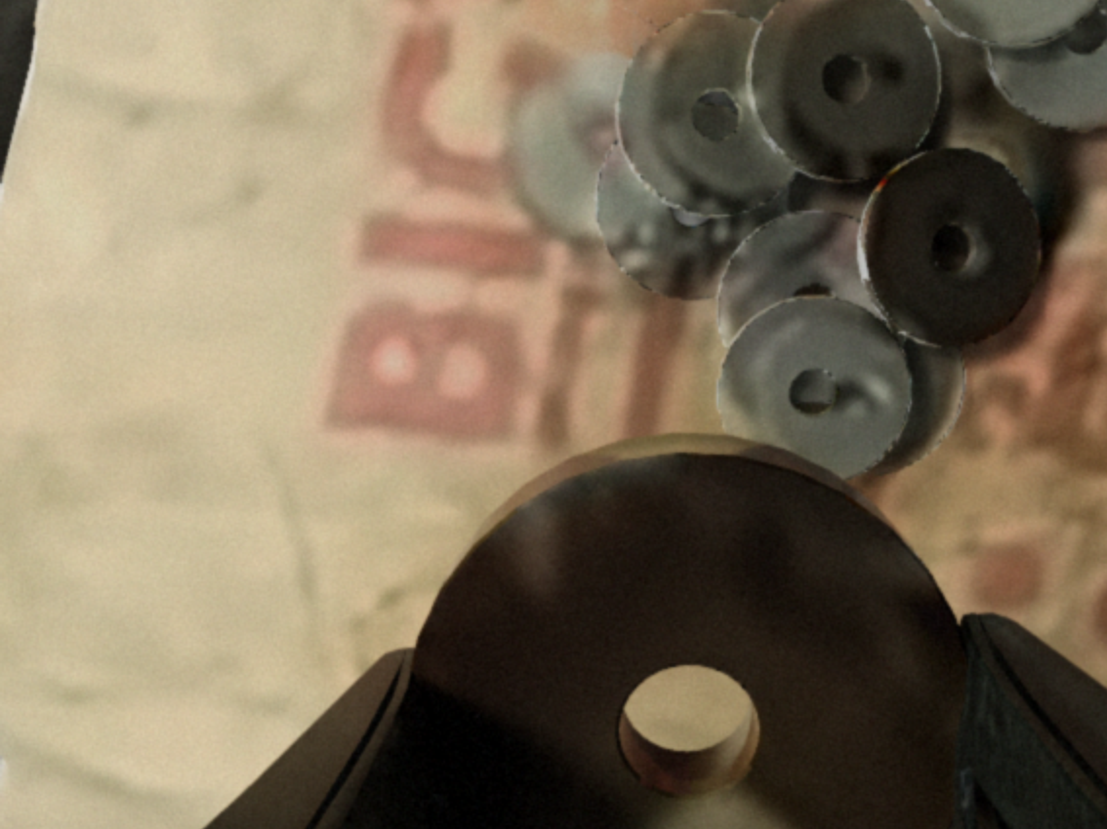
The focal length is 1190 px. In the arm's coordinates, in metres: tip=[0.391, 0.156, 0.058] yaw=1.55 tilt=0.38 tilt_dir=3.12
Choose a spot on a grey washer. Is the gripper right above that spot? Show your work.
Grey washer: at (692, 168)
Spot straight below the gripper: (667, 486)
Gap right in the picture ≈ 0.007 m
Gap up in the picture ≈ 0.046 m
Picture right, in the arm's axes = (cos(yaw), sin(yaw)) = (cos(1.55), sin(1.55)) = (0.021, 1.000)
Picture up, in the arm's axes = (-sin(yaw), cos(yaw)) = (-1.000, 0.021)
Move = gap right × picture right + gap up × picture up = 0.007 × (0.021, 1.000) + 0.046 × (-1.000, 0.021) = (-0.046, 0.008) m
Target = tip + move = (0.391, 0.156) + (-0.046, 0.008) = (0.345, 0.164) m
Length of the move = √((-0.046)² + 0.008²) = 0.047 m
Lined up (within 0.02 m)? 0.047 ≥ 0.02, so no
